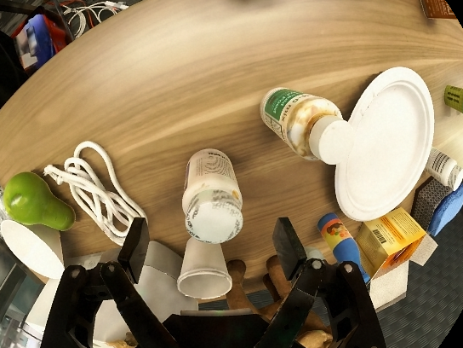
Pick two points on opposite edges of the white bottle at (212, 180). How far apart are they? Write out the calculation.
Actual size ≈ 4.0 cm
Edge pixels: (184, 183), (235, 178)
Apparent size = √((235 - 184)² + (183 - 178)²) = 51 px
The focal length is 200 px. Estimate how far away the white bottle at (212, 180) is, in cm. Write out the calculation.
Depth = focal length × actual size / apparent size = 200 × 4.0 / 51 = 15.7 cm
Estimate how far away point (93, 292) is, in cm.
8.1
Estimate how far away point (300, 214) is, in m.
0.239
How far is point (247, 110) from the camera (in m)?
0.181
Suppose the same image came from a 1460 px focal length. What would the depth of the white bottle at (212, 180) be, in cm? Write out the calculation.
Depth = focal length × actual size / apparent size = 1460 × 4.0 / 51 = 114.5 cm
